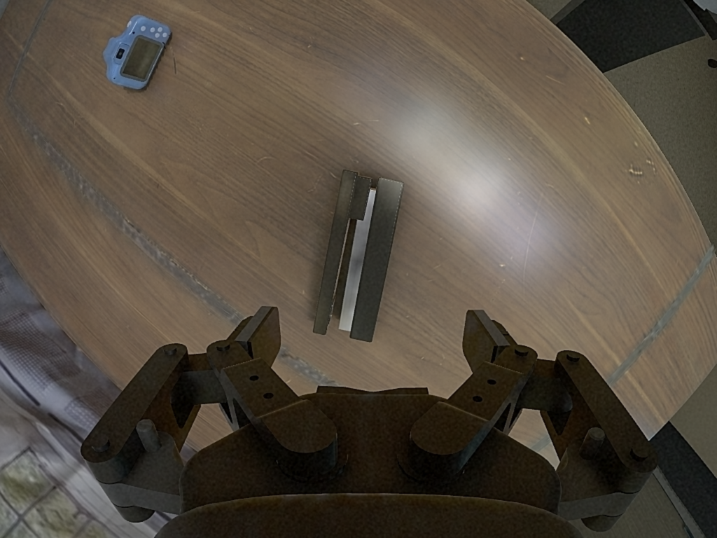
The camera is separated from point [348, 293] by thirty-one centimetres.
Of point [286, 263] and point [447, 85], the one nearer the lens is point [447, 85].
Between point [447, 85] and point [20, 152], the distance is sixty-four centimetres.
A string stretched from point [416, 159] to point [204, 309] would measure twenty-eight centimetres.
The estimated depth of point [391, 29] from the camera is twenty-six centimetres.
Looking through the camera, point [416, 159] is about twenty-nine centimetres away.
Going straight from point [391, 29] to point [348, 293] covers twenty-six centimetres.
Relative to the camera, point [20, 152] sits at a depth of thirty-three centimetres.
